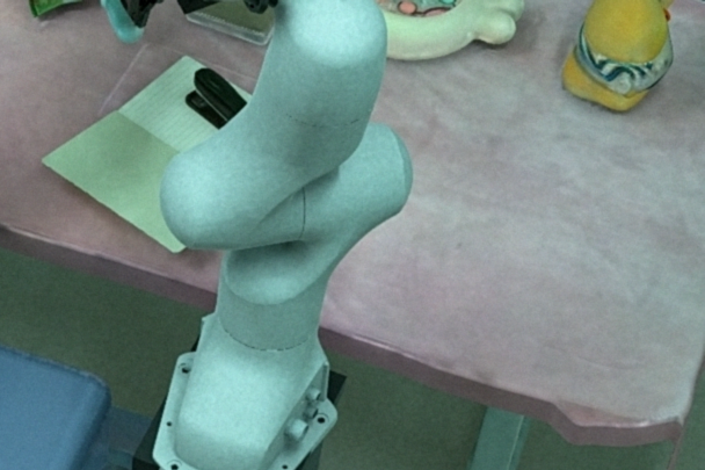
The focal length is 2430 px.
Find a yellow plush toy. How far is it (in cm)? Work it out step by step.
Location: (605, 52)
Edges: (569, 55), (672, 55)
Size in the image = 672 - 569 = 103 px
Real size: about 12.5 cm
Depth = focal length * real size / size in the image = 2430 * 12.5 / 103 = 294.9 cm
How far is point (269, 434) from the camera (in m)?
2.552
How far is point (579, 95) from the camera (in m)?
3.029
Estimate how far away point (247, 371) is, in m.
2.548
